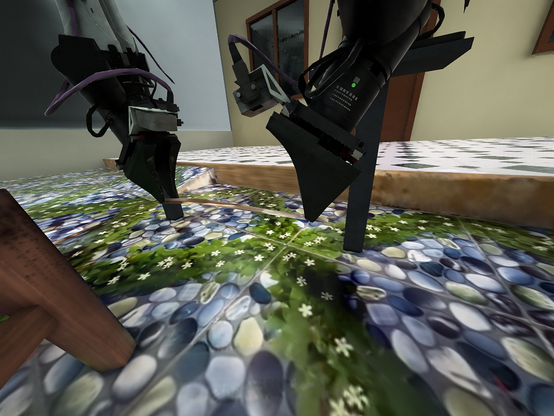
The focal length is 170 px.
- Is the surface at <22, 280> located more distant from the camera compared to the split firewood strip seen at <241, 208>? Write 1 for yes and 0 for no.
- 0
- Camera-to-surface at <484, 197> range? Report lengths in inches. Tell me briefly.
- Looks like 19.6 in.
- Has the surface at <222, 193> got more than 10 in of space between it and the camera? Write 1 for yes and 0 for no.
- 1
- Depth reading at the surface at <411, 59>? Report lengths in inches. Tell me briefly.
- About 9.5 in from the camera.
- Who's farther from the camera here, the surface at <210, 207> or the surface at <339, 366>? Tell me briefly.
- It's the surface at <210, 207>.
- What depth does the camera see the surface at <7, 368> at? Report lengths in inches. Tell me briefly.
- About 4.8 in.
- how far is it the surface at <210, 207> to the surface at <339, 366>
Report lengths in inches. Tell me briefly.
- Approximately 26.3 in.
